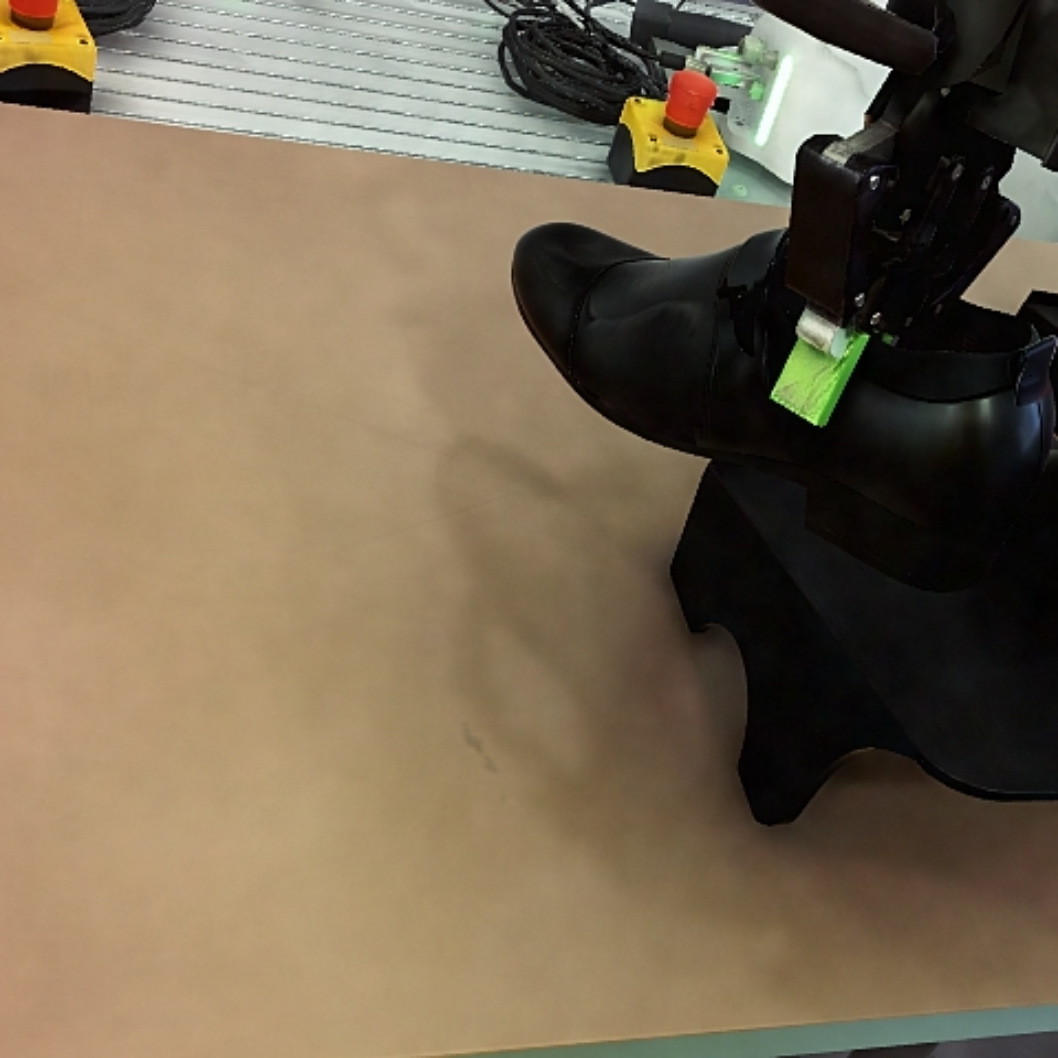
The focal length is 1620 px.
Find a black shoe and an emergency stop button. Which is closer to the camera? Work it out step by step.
Black shoe: pixel (909, 512), depth ≈ 59.2 cm
Emergency stop button: pixel (679, 159), depth ≈ 127.3 cm
Depths: 59.2 < 127.3
Closer to the camera: black shoe
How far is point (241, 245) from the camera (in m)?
0.874
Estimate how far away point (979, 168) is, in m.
0.567
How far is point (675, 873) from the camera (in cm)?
65.3
